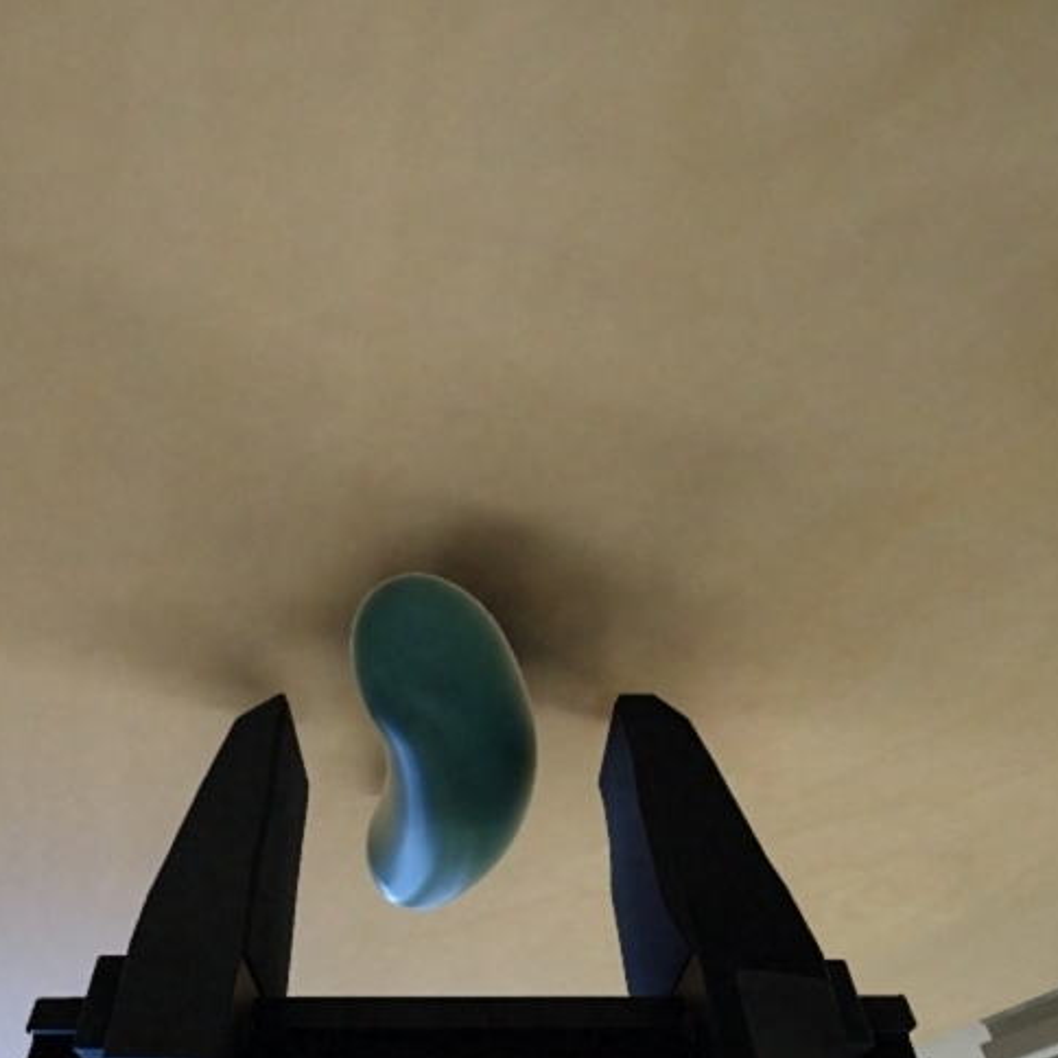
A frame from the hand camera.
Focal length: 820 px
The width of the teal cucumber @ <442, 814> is 21 millimeters.
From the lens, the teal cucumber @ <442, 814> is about 111 millimeters away.
